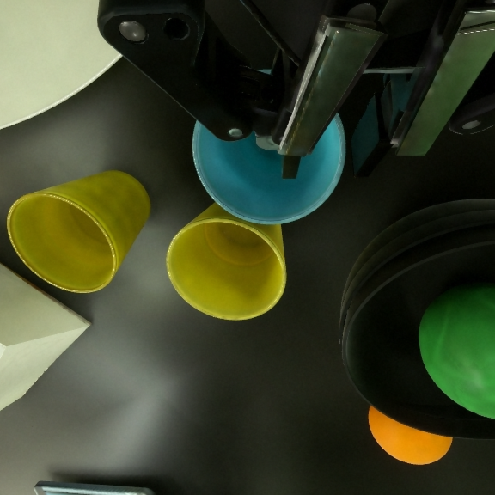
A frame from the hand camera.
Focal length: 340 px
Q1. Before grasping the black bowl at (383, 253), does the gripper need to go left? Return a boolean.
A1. False

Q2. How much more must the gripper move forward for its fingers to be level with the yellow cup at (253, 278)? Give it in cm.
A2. 10.1cm.

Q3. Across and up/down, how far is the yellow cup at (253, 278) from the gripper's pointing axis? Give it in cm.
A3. 3.8cm to the left; 4.7cm down.

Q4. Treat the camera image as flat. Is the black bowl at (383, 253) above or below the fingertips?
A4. Below.

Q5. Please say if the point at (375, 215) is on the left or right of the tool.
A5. Right.

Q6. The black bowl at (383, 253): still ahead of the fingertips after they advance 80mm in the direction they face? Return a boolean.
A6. False

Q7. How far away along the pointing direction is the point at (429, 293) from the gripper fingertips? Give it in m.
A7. 0.102m.

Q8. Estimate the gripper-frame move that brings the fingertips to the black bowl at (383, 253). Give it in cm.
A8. 4.2cm to the right; 3.9cm down; 4.5cm forward.

